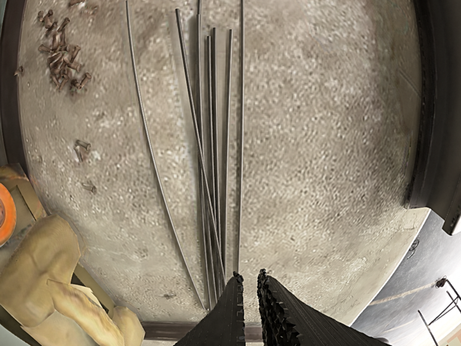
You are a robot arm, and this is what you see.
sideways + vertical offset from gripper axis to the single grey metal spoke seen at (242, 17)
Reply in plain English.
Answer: Aligning the claw with the single grey metal spoke seen at (242, 17) in the gripper's own frame takes 0.2 centimeters to the left and 13.2 centimeters up.
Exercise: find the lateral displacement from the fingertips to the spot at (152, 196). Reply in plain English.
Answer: The left/right gap between the gripper fingers and the spot at (152, 196) measures 6.2 centimeters to the left.
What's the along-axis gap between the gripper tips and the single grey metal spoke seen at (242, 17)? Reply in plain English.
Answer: In the pointing direction, the distance still to close between the jaws and the single grey metal spoke seen at (242, 17) is 3.5 centimeters.
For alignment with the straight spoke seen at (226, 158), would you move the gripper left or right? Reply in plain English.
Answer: Relative to the gripper, the straight spoke seen at (226, 158) is on the left.
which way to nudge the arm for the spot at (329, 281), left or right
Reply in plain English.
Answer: With respect to the fingers, the spot at (329, 281) is located on the right.
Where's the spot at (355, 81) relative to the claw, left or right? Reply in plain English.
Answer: Aligning the TCP with the spot at (355, 81) requires a shift to the right.
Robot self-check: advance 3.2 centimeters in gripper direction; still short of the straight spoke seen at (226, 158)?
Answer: Yep.
